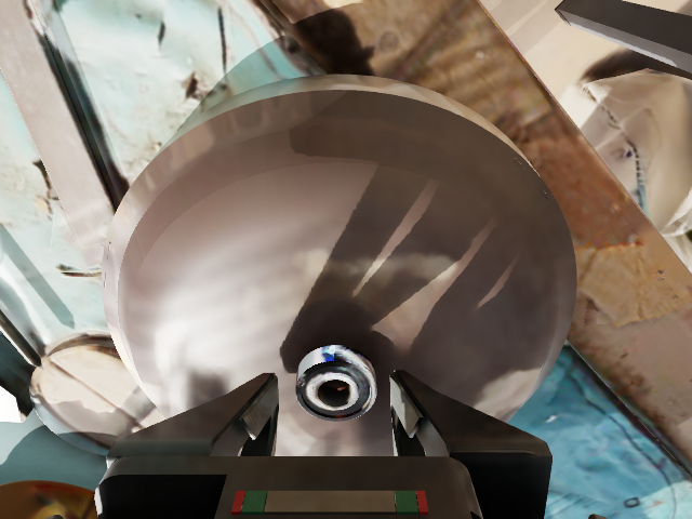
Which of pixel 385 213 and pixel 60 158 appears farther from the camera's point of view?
pixel 60 158

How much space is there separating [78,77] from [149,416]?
0.537ft

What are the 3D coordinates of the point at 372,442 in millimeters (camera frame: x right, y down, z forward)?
(10, 72, 213)

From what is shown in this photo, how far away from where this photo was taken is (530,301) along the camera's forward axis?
187 mm

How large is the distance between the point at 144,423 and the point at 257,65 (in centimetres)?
18.6

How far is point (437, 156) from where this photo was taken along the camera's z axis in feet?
0.561

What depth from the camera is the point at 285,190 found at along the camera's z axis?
16.6cm

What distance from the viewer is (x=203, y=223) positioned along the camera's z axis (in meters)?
0.172

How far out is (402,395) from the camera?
5.83 inches

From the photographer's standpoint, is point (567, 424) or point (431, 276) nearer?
point (431, 276)

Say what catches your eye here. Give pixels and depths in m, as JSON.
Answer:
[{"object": "small ball bearing", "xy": [345, 409], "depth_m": 0.191}]

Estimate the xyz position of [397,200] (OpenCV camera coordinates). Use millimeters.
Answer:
(16, -18, 166)

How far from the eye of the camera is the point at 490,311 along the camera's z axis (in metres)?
0.183

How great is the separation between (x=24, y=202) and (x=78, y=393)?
0.323 ft

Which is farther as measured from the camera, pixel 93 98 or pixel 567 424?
pixel 567 424

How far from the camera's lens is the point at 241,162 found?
0.170m

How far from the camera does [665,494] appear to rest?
1.016ft
